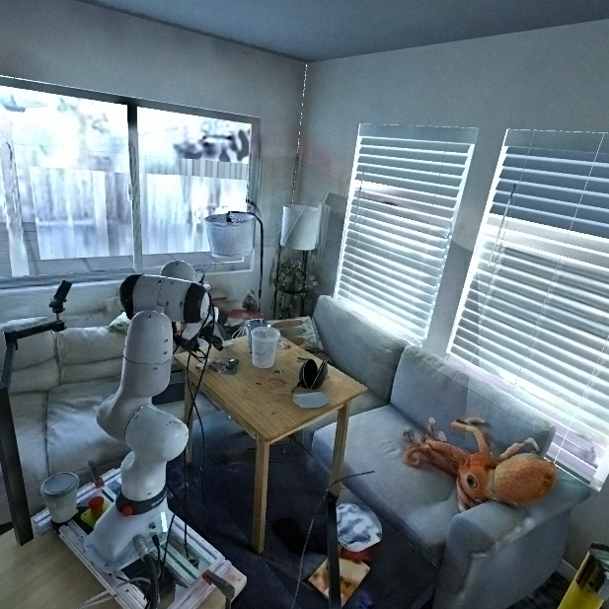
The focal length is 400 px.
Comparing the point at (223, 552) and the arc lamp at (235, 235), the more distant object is the arc lamp at (235, 235).
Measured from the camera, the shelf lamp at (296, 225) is 284 centimetres away.
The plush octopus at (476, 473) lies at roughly 167 centimetres from the camera.
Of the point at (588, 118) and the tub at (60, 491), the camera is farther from the point at (588, 118).
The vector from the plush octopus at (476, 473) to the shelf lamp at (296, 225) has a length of 188 centimetres.
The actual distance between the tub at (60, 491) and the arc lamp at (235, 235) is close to 196 centimetres.
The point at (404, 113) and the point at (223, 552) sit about 238 centimetres from each other.
